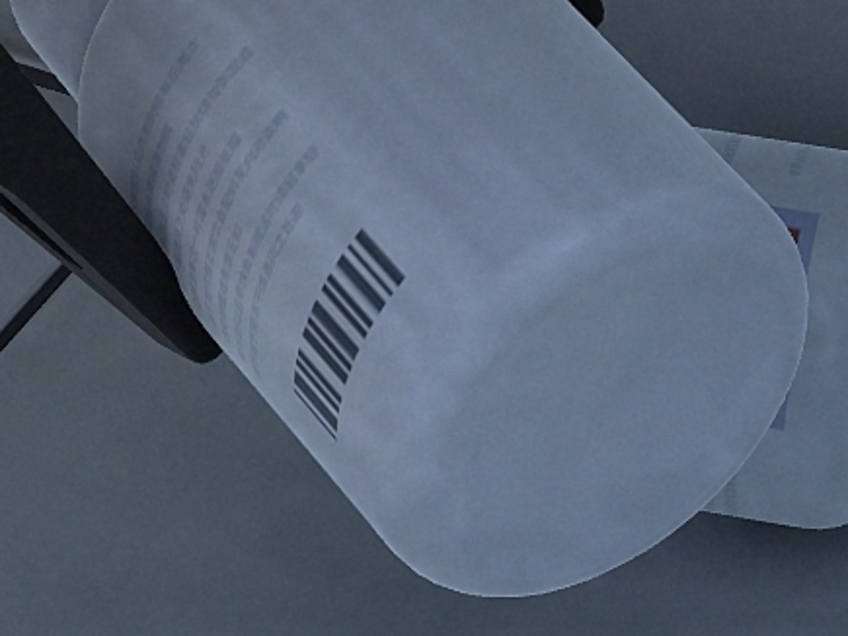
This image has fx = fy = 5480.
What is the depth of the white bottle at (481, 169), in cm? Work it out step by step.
True size ≈ 4.9 cm
Edges: (257, 390), (610, 43)
Apparent size = √((610 − 257)² + (390 − 43)²) = 495 px
Distance = focal length × true size / apparent size = 5480 × 4.9 / 495 = 54.2 cm
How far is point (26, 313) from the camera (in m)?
0.766
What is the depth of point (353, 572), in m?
0.719
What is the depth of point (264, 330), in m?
0.536
